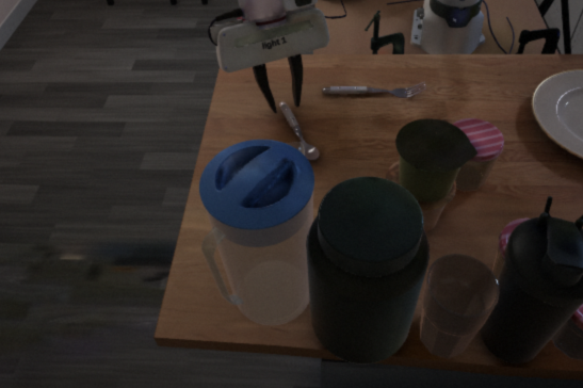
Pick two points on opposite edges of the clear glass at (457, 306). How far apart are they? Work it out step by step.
Actual size ≈ 7.6 cm
Edges: (422, 299), (490, 313)
Apparent size = √((490 - 422)² + (313 - 299)²) = 69 px
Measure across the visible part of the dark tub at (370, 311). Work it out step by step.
Actual size ≈ 11.8 cm
Edges: (309, 286), (417, 299)
Apparent size = √((417 - 309)² + (299 - 286)²) = 109 px
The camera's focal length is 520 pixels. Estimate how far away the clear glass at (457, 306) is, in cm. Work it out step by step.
Depth = focal length × actual size / apparent size = 520 × 7.6 / 69 = 57.3 cm
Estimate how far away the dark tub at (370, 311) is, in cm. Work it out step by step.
Depth = focal length × actual size / apparent size = 520 × 11.8 / 109 = 56.3 cm
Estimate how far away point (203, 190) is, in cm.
54.6
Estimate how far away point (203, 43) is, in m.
2.713
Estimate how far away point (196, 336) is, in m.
0.689
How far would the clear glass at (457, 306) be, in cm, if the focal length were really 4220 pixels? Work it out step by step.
Depth = focal length × actual size / apparent size = 4220 × 7.6 / 69 = 464.8 cm
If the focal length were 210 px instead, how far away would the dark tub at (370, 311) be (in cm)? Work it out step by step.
Depth = focal length × actual size / apparent size = 210 × 11.8 / 109 = 22.7 cm
